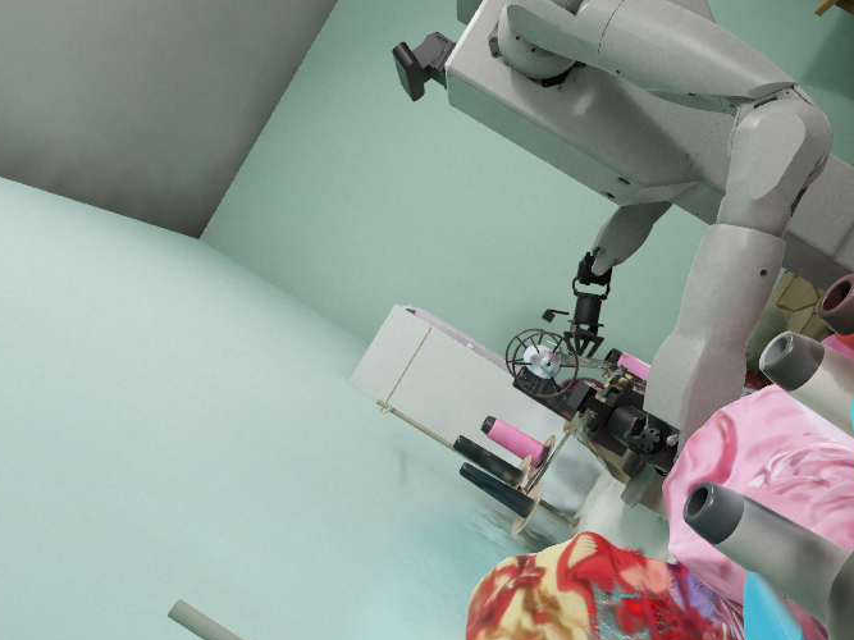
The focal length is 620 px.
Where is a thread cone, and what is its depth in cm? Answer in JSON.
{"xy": [829, 384], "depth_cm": 43.3}
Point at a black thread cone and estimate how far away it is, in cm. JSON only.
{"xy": [497, 466], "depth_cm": 141.0}
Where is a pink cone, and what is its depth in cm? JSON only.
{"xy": [512, 444], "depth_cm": 149.0}
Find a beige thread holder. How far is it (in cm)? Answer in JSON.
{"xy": [538, 493], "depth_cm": 132.2}
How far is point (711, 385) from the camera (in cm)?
81.1
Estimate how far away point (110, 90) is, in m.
2.114
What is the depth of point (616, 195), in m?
1.216
